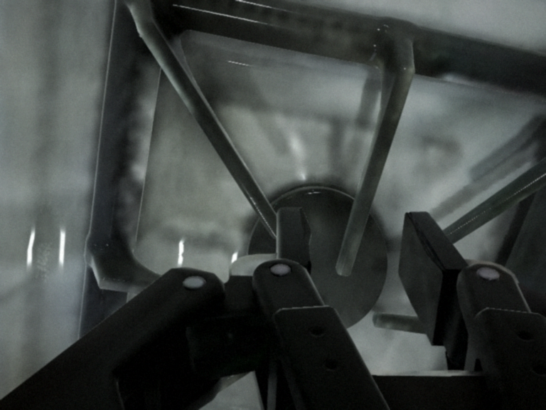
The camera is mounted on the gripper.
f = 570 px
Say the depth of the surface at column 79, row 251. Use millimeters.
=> From where the picture was taken, the surface at column 79, row 251 is about 280 mm away.
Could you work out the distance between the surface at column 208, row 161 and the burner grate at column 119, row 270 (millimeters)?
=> The Euclidean distance from the surface at column 208, row 161 to the burner grate at column 119, row 270 measures 67 mm.
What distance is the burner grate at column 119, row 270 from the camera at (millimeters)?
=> The burner grate at column 119, row 270 lies at roughly 259 mm from the camera.
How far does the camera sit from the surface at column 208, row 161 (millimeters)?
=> The camera's distance to the surface at column 208, row 161 comes out to 281 mm.
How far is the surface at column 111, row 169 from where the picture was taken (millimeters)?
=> Seen from the camera, the surface at column 111, row 169 lies at a depth of 256 mm.
